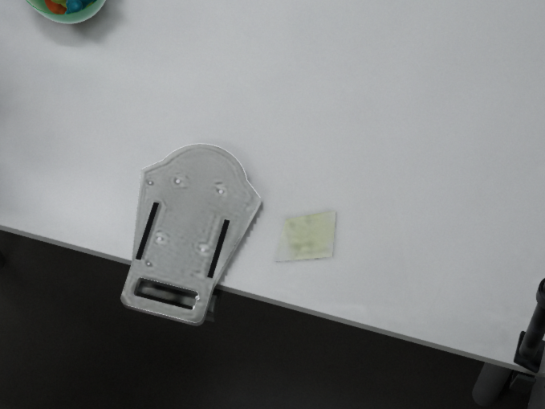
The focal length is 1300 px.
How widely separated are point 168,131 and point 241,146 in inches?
4.73

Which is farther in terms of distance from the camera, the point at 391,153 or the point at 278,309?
the point at 278,309

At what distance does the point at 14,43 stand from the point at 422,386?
1021 mm

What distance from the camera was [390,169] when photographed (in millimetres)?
2023

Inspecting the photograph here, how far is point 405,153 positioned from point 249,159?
24.5cm

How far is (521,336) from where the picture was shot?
1906mm

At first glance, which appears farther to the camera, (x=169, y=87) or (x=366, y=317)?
(x=169, y=87)

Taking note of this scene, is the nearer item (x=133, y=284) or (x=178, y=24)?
(x=133, y=284)

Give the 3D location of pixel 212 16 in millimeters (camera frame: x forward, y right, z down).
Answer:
(2133, -99, -308)

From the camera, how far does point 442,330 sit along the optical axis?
1.928 meters

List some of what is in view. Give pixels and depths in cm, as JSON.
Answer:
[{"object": "sticky note", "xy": [305, 241], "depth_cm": 198.5}, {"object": "grey metal plate", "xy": [193, 190], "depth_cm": 200.5}]

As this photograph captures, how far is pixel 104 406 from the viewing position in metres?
2.534

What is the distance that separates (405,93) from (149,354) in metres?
0.824

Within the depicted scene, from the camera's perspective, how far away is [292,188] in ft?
6.625

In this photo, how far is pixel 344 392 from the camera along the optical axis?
2.522 meters

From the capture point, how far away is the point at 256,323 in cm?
257.9

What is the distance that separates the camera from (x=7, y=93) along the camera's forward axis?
2.100 meters

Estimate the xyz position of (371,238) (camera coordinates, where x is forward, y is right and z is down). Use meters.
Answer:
(1.985, 0.151, 0.051)
